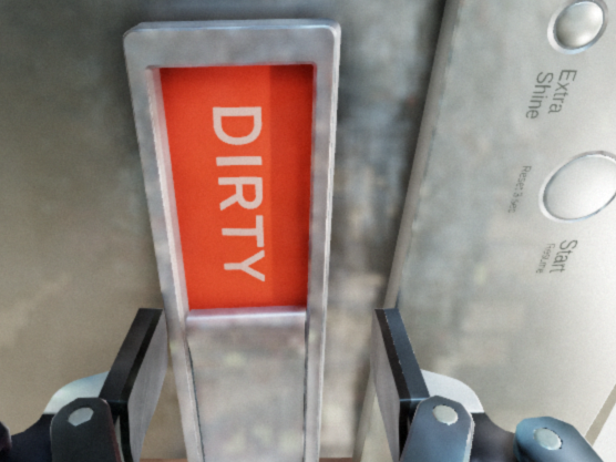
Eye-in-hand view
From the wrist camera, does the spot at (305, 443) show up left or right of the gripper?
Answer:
right
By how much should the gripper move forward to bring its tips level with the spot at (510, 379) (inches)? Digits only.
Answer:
0.2
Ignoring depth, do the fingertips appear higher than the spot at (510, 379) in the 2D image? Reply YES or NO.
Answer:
YES
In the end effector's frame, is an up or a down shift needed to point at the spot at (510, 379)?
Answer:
down
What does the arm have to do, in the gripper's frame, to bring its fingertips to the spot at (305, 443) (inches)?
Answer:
0.5 right, 2.2 down, 0.3 forward
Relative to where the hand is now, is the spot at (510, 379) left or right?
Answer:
right
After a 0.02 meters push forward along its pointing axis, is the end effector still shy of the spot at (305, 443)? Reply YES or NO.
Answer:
NO
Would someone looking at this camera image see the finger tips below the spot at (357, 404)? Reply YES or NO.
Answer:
NO
